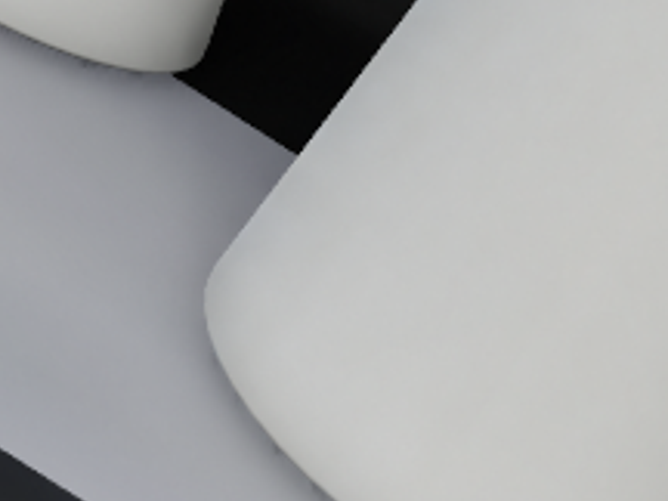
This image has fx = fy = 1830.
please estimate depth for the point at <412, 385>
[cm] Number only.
19.5

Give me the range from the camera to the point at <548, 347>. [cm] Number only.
19.0

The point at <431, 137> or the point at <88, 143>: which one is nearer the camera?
point at <431, 137>

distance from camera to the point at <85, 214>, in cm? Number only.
23.0

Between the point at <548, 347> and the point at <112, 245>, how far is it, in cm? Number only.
6.3

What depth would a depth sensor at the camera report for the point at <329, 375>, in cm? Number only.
20.0

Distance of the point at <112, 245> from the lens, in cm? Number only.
22.7

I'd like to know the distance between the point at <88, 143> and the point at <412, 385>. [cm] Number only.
7.3

